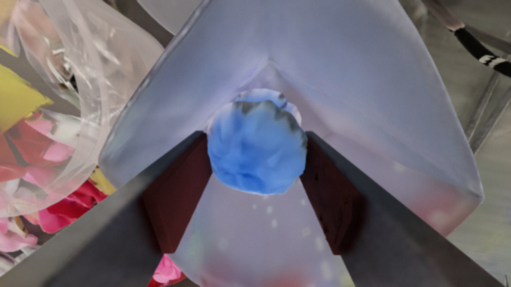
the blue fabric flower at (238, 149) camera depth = 6 centimeters.
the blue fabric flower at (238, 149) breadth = 4 centimeters.
